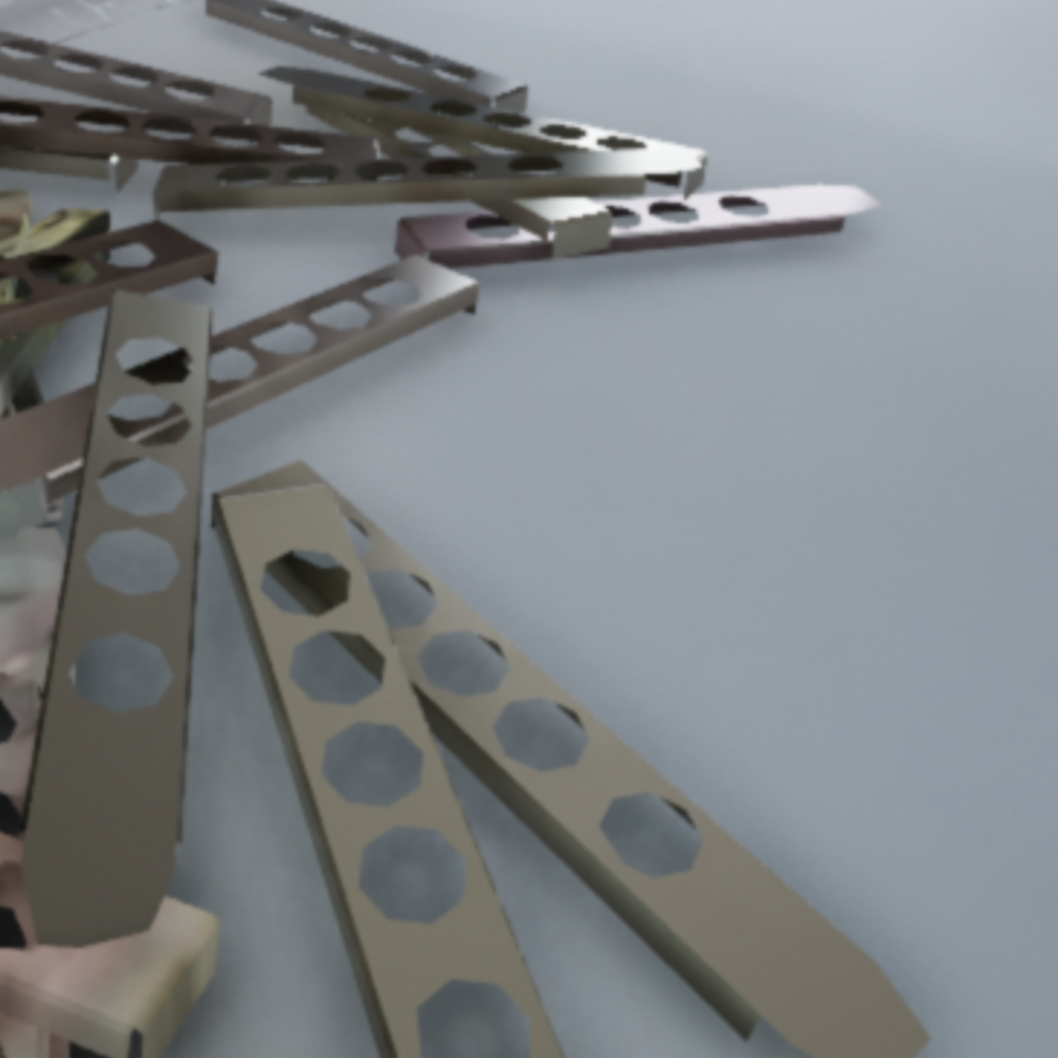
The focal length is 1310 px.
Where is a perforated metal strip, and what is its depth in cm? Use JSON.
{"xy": [111, 801], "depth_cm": 14.4}
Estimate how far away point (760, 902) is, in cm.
15.1
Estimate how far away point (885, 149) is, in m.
0.37
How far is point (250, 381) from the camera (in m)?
0.22
